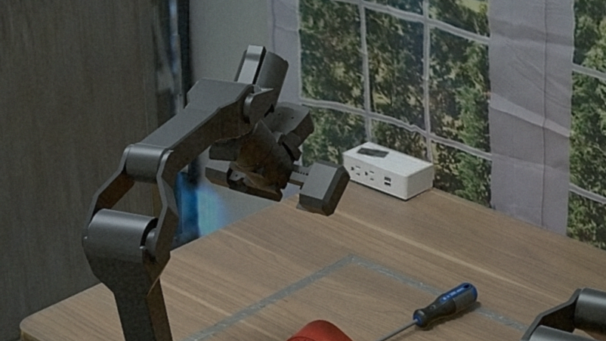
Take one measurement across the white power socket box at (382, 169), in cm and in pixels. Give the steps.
Physical size ≈ 15.9 cm
Opposite edges: (342, 155), (432, 187)
Size in the image = √((432 − 342)² + (187 − 155)²) = 96 px
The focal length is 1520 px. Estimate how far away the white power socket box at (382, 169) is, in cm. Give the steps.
Distance = focal length × physical size ÷ size in the image = 1520 × 15.9 ÷ 96 = 251.8 cm
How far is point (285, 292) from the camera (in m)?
2.212
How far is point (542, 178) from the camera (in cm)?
237.2
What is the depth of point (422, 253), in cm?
232.2
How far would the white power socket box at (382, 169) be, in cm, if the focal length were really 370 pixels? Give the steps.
Distance = focal length × physical size ÷ size in the image = 370 × 15.9 ÷ 96 = 61.3 cm
